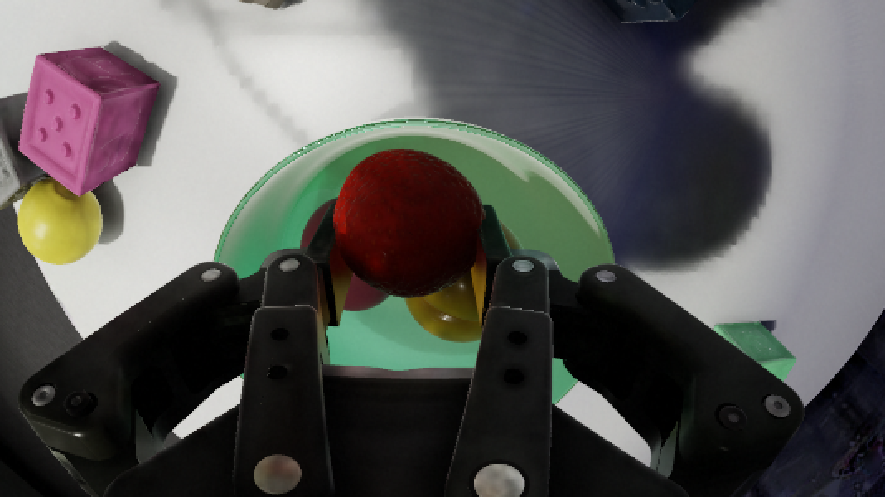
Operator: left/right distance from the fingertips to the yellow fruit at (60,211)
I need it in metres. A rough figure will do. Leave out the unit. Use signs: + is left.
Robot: +0.20
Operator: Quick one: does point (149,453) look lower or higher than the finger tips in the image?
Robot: lower
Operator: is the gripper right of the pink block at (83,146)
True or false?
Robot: true
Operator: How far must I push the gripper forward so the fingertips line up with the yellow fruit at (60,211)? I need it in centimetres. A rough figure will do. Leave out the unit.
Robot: 3
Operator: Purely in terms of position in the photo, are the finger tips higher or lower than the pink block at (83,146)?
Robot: lower
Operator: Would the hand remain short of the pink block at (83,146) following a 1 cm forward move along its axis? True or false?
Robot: true
